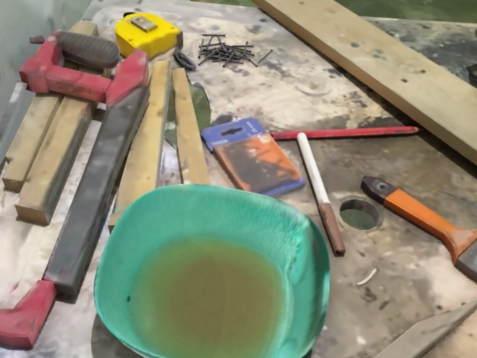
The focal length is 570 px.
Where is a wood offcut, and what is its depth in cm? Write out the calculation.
Pixel: (51, 182)
Opposite edges: (38, 152), (72, 166)
Size in the image = sqrt((72 - 38)^2 + (166 - 152)^2) = 37 px
Real size ≈ 3.6 cm
Distance from the camera = focal length * real size / size in the image = 570 * 3.6 / 37 = 55.5 cm
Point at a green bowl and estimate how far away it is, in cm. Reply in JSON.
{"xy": [268, 278], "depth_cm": 47.0}
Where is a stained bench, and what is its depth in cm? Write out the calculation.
Pixel: (360, 207)
Opposite edges: (342, 202), (379, 216)
Size in the image = sqrt((379 - 342)^2 + (216 - 202)^2) = 40 px
Real size ≈ 3.8 cm
Distance from the camera = focal length * real size / size in the image = 570 * 3.8 / 40 = 54.1 cm
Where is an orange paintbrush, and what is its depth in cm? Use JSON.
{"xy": [471, 258], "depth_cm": 49.4}
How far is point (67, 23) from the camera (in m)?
0.901
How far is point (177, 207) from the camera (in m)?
0.486
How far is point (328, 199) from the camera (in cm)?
54.6
